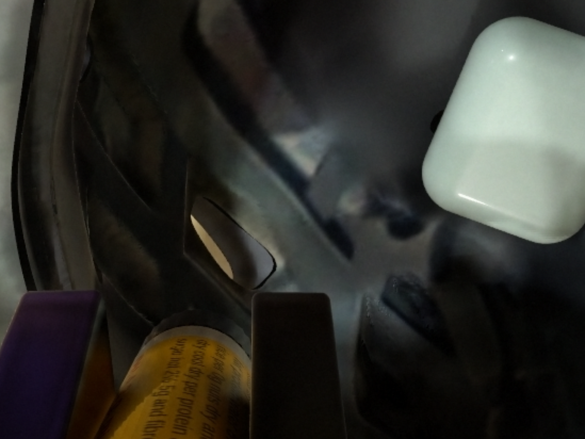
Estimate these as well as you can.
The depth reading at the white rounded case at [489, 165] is 222mm.
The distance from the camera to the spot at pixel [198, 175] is 239mm.
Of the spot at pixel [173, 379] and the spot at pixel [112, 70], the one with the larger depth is the spot at pixel [112, 70].
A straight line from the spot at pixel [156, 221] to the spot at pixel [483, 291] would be 97mm long.
